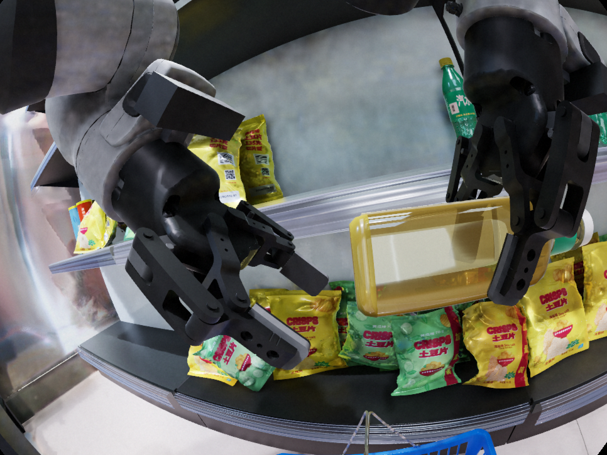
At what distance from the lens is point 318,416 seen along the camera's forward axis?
0.43 m

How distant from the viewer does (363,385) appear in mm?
496

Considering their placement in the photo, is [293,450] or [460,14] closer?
[460,14]

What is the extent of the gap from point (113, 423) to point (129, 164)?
3.673 feet

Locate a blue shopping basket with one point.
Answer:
(478, 438)

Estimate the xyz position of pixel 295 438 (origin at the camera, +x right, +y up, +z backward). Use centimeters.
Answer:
(-1.8, -52.5, -48.9)

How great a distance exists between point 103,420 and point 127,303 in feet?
2.02

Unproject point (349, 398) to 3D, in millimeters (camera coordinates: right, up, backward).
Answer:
(101, -370, -468)

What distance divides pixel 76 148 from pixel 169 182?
9.6 centimetres

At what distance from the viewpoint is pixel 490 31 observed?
0.09 m

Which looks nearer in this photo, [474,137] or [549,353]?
[474,137]

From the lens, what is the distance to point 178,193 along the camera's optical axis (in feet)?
0.46

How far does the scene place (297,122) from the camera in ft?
1.97

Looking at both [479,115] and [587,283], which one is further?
[587,283]

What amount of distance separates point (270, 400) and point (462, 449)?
48.2cm

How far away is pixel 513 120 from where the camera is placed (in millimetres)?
105

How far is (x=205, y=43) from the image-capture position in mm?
458

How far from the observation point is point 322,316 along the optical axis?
57.0cm
